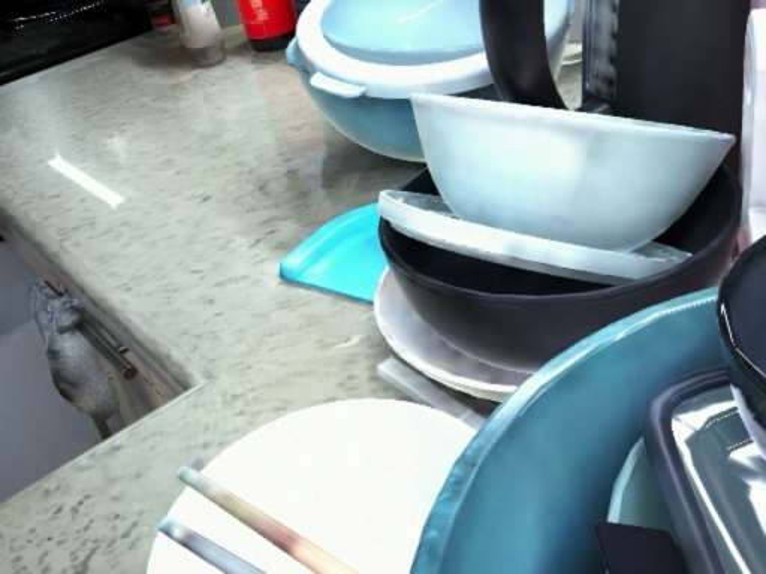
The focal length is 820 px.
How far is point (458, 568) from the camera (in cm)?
20.5
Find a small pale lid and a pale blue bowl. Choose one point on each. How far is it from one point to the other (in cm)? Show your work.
Small pale lid: pixel (522, 254), depth ≈ 32.2 cm
Pale blue bowl: pixel (554, 187), depth ≈ 33.7 cm
Offset in the image plane ≈ 3.2 cm
Depth offset = 33.7 - 32.2 = 1.5 cm
Distance = √(offset in the image plane² + depth offset²) = √(3.2² + 1.5²) = 3.5 cm
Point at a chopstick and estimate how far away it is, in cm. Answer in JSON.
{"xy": [268, 531], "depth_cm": 18.7}
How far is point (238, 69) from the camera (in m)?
0.940
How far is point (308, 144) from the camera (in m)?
0.716
